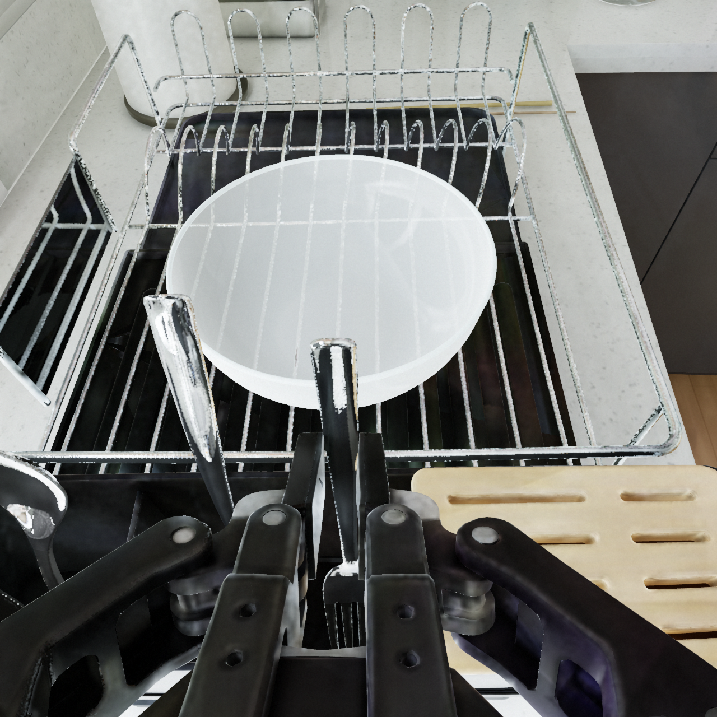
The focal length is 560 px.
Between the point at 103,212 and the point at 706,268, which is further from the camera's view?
the point at 706,268

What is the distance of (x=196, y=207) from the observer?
0.493 meters

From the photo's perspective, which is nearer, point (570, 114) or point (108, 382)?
point (108, 382)

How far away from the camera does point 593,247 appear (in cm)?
51.7

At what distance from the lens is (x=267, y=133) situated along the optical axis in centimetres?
55.4

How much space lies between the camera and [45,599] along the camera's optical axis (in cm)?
9.8

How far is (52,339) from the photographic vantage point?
338mm

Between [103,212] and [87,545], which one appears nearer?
[87,545]

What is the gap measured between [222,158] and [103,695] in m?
0.505

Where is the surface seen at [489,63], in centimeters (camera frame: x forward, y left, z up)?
(71.4, -16.7, 37.6)

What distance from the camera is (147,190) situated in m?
0.413

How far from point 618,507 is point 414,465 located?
0.159 metres

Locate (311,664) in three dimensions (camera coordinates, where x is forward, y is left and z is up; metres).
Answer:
(0.088, 0.007, -0.048)

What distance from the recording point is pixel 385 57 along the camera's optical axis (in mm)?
730

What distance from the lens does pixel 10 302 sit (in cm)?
29.8

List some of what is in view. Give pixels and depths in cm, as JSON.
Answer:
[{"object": "fork", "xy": [327, 358], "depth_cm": 13.4}, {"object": "spoon", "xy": [38, 521], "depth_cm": 19.8}, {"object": "dish rack", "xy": [516, 383], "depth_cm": 35.9}]

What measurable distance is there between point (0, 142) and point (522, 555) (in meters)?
0.673

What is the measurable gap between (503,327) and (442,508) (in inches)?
8.99
